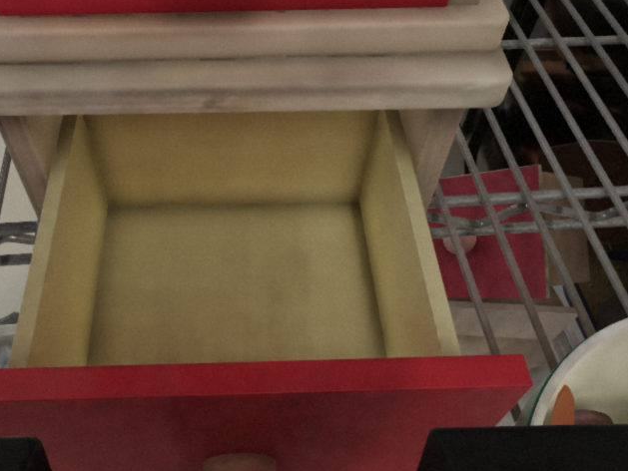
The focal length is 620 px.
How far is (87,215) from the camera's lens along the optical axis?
0.215 m

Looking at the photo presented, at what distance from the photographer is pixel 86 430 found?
0.129m

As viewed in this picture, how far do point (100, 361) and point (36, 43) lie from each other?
11.0cm

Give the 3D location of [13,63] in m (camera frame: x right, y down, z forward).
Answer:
(-0.079, -0.045, 0.157)

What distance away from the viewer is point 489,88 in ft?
0.553

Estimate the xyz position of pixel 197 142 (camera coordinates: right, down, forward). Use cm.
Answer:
(-4.3, -3.5, 22.6)

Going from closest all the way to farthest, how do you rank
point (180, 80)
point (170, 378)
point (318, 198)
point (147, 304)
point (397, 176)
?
1. point (170, 378)
2. point (180, 80)
3. point (397, 176)
4. point (147, 304)
5. point (318, 198)

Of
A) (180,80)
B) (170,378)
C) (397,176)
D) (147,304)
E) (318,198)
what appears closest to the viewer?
(170,378)

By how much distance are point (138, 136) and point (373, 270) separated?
101 mm

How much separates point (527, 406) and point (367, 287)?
7.7 cm

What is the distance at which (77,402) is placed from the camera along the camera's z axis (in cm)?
11.7

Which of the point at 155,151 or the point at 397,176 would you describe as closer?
the point at 397,176

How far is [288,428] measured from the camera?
137 mm

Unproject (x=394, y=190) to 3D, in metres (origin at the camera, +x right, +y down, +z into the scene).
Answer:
(0.026, -0.015, 0.206)

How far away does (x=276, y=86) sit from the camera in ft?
0.525

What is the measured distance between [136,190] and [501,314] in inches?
15.98

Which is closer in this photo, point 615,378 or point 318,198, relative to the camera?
point 615,378

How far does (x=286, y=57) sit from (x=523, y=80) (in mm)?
1123

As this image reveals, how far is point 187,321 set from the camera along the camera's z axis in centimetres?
22.3

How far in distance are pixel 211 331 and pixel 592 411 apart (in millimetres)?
132

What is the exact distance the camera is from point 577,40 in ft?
1.251

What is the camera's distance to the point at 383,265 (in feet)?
0.734

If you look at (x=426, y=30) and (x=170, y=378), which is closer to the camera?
(x=170, y=378)
